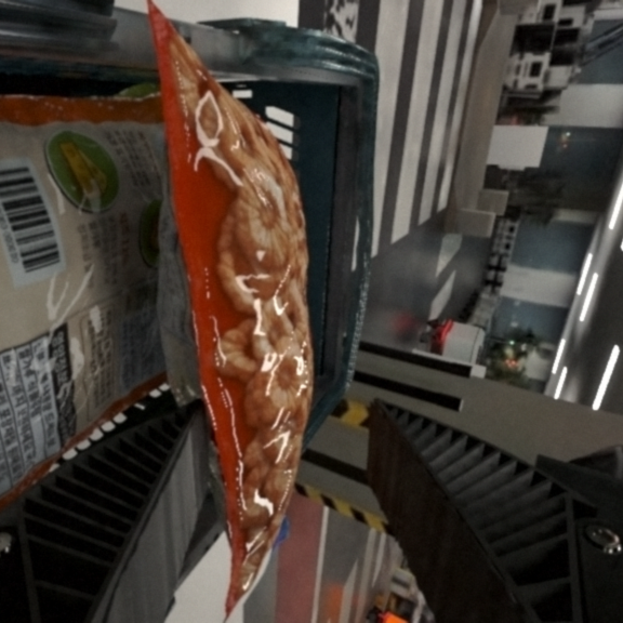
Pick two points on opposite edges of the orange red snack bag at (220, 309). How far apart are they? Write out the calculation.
Physical size ≈ 4.9 cm
Endpoints: (157, 312), (307, 305)
Size in pixels = √((307 − 157)² + (312 − 305)²) = 150 px
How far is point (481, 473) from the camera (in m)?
0.096
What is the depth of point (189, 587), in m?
0.522
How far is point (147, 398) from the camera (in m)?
0.290
